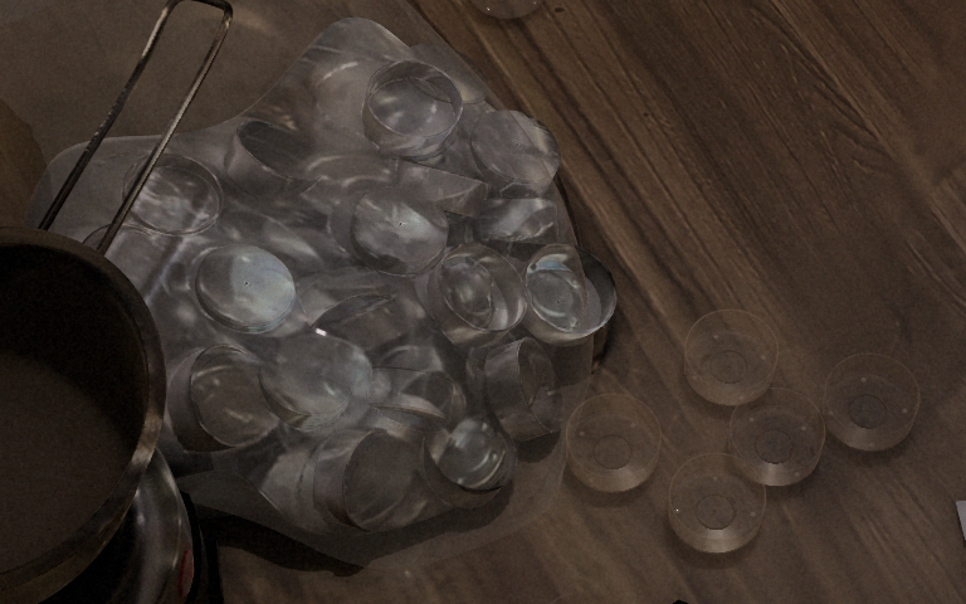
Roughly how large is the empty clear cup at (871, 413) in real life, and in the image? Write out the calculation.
True size ~ 3.9 cm
Endpoints: (871, 353), (871, 451)
Apparent size = 451 - 353 = 98 px
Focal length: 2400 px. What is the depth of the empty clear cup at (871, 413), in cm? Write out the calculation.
Depth = focal length * true size / apparent size = 2400 * 3.9 / 98 = 95.5 cm
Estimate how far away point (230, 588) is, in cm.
91.3
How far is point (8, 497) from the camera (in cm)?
84.0
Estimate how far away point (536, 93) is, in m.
1.027
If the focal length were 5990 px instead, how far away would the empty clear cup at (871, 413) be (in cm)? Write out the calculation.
Depth = focal length * true size / apparent size = 5990 * 3.9 / 98 = 238.4 cm
